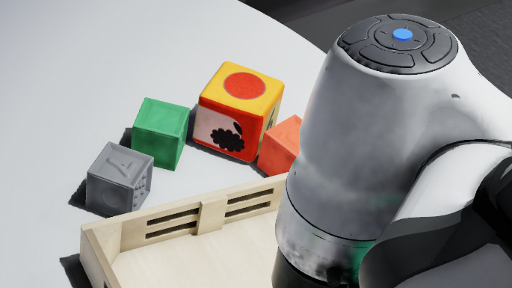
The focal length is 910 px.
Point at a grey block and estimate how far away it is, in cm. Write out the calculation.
Position in the image: (110, 183)
Endpoints: (106, 214), (130, 148)
Span in the image = √((130 - 106)² + (214 - 148)²) = 70 px
Physical span ≈ 7.4 cm
Depth = focal length · physical span / span in the image = 910 · 7.4 / 70 = 96.2 cm
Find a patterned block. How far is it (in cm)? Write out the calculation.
Position in the image: (248, 104)
Endpoints: (221, 151), (253, 69)
Span in the image = √((253 - 221)² + (151 - 69)²) = 88 px
Physical span ≈ 10.2 cm
Depth = focal length · physical span / span in the image = 910 · 10.2 / 88 = 105.5 cm
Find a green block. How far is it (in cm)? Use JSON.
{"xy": [165, 120], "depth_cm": 102.4}
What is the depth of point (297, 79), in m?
1.191
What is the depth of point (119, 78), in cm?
114.4
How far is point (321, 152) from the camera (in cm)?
56.5
